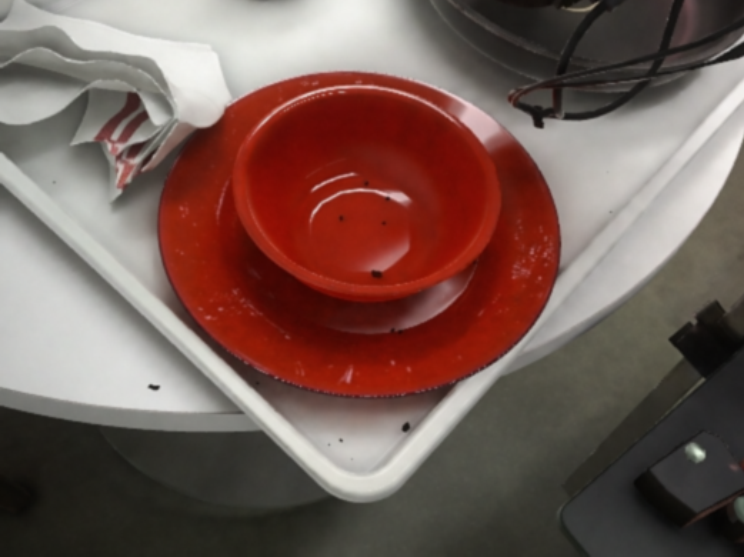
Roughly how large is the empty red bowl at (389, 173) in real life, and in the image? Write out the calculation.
Real size ≈ 16.2 cm
Opposite edges: (233, 193), (501, 193)
Size in the image = 501 − 233 = 268 px
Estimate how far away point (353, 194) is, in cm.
58.8
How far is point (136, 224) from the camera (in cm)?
55.4
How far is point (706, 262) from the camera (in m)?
1.548
